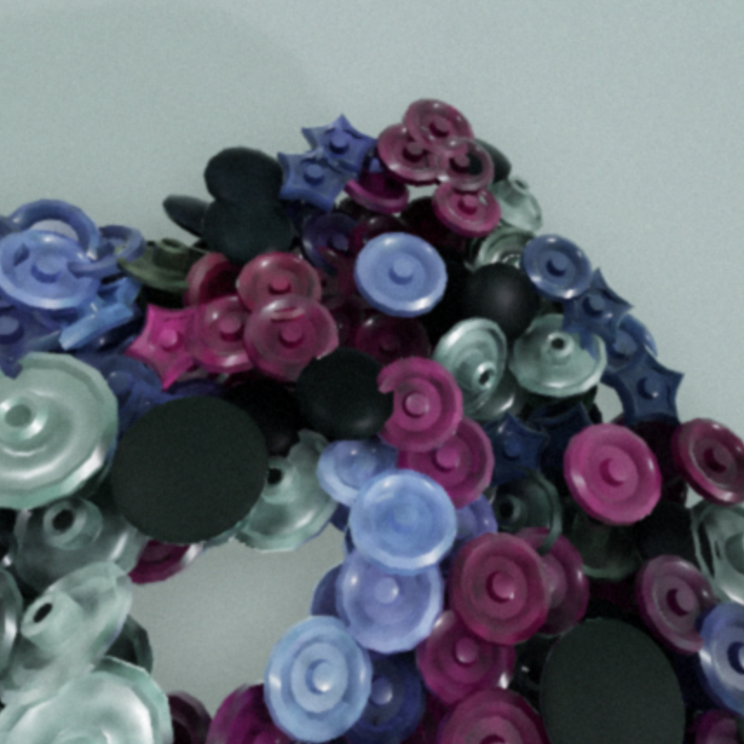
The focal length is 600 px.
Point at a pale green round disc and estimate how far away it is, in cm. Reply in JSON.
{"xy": [6, 458], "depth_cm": 6.8}
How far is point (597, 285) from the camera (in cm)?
9.9
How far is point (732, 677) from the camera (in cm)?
7.5
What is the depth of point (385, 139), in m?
0.099
